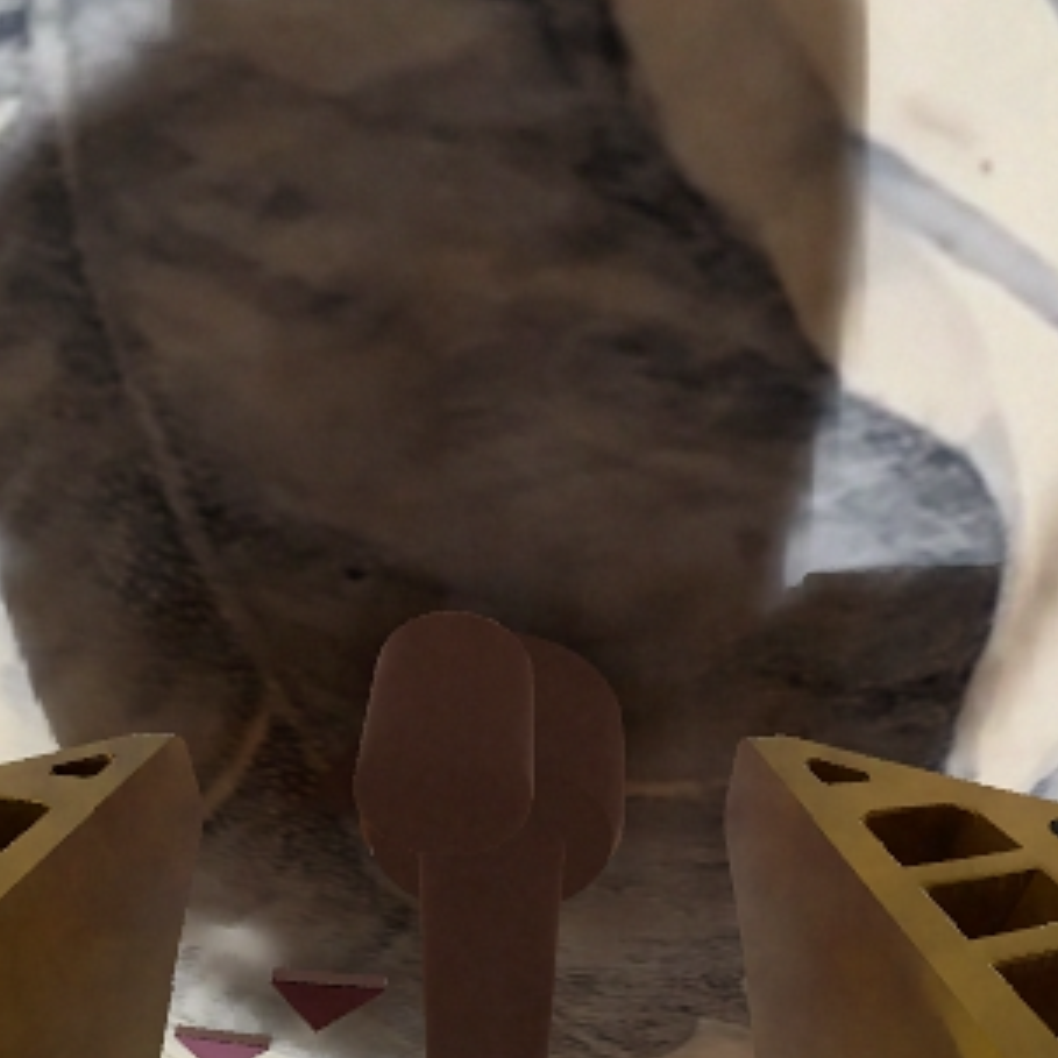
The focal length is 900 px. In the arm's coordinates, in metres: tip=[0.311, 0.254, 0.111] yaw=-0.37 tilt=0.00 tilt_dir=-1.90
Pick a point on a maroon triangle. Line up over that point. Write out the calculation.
Maroon triangle: pixel (319, 993)
Going straight down, the gripper lands at: (458, 693)
Error right in the picture ~ -0.025 m
Error up in the picture ~ -0.066 m
Picture right, in the arm's axes = (cos(yaw), sin(yaw)) = (cos(-0.37), sin(-0.37)) = (0.932, -0.362)
Picture up, in the arm's axes = (-sin(yaw), cos(yaw)) = (0.362, 0.932)
Move = error right * picture right + error up * picture up = -0.025 * (0.932, -0.362) + (-0.066) * (0.362, 0.932) = (-0.047, -0.052) m
New position = tip + move = (0.311, 0.254) + (-0.047, -0.052) = (0.264, 0.202) m
Distance to move = sqrt((-0.047)**2 + (-0.052)**2) = 0.070 m
Already lined up (within 0.02 m)? 0.070 >= 0.02, so no
